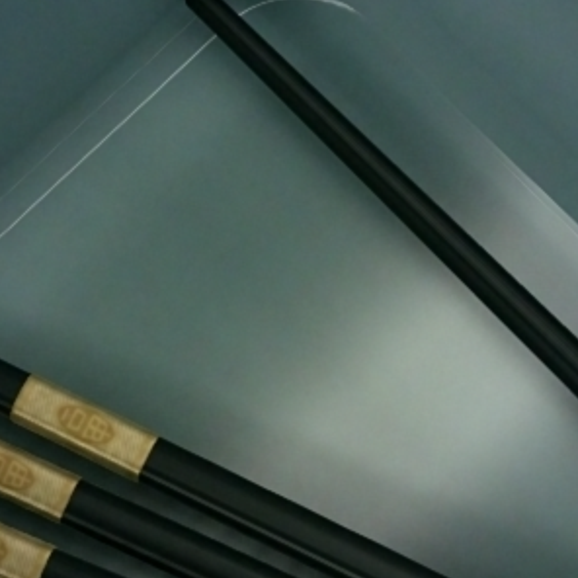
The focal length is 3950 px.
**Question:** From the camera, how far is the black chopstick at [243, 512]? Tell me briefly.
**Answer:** I'd estimate 53.6 centimeters.

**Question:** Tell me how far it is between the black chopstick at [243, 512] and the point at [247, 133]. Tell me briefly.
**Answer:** Somewhere around 5.6 centimeters.

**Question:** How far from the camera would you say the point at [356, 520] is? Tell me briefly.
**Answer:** The camera is 54.5 centimeters from the point at [356, 520].

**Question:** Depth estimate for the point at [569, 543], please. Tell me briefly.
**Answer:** The depth is 54.4 centimeters.

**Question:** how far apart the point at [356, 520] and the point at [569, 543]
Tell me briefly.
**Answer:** roughly 2.9 centimeters

